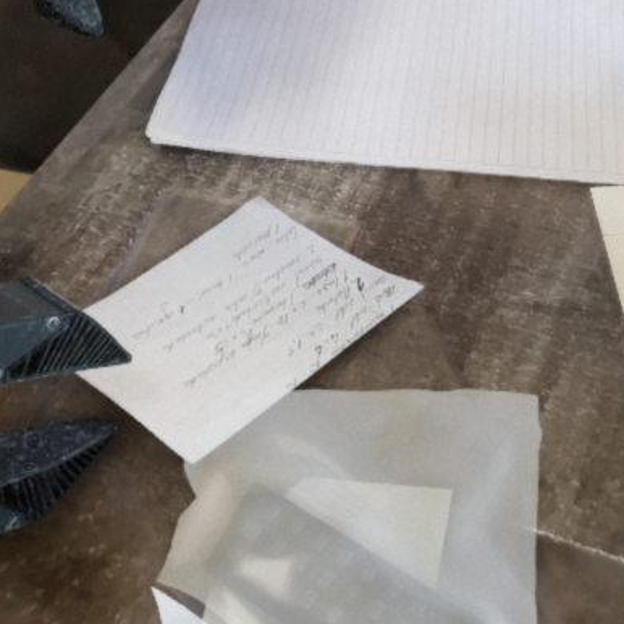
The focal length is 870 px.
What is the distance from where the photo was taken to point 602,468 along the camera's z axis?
0.353 meters

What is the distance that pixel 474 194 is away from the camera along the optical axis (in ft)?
1.500

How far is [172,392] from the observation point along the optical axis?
0.370 meters

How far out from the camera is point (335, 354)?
0.387 metres

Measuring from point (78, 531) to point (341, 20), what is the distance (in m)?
0.355

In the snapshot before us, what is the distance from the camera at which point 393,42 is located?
53.8 centimetres

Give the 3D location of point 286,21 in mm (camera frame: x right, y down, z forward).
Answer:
(-14, -179, 557)

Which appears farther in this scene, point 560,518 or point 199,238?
point 199,238

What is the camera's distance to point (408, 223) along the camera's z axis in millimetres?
448

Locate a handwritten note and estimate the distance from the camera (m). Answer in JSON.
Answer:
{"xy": [320, 298], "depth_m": 0.416}

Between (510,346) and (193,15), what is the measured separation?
1.031 ft

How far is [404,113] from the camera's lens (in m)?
0.497

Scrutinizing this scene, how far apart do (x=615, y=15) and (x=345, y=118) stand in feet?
0.624

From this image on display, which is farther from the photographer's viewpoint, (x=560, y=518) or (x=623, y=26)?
(x=623, y=26)

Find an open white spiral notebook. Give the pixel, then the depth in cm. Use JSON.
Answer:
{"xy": [299, 15], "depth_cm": 56.1}

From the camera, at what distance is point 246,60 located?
0.535 m

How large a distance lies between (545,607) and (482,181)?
0.232 metres

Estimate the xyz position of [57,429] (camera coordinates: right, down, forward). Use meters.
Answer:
(-0.103, 0.049, 0.362)
